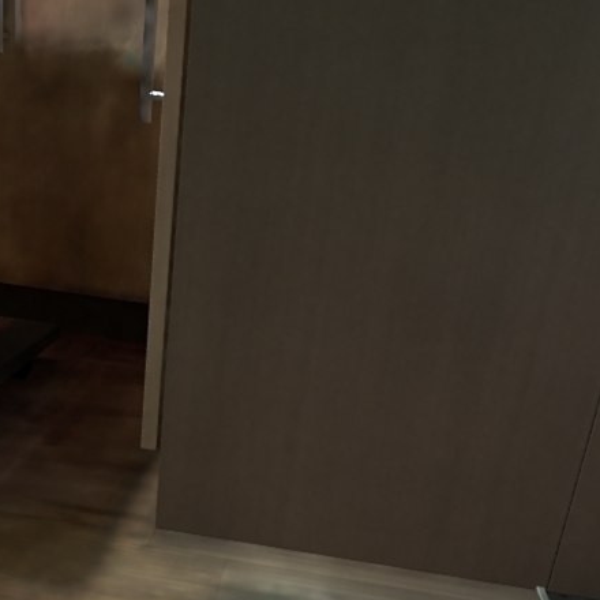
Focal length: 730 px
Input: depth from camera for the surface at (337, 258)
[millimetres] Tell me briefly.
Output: From the lens, the surface at (337, 258) is about 734 mm away.
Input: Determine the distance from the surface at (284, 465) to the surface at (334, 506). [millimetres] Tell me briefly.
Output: Going straight from the surface at (284, 465) to the surface at (334, 506) covers 74 mm.
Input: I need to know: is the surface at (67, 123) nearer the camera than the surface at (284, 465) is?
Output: no
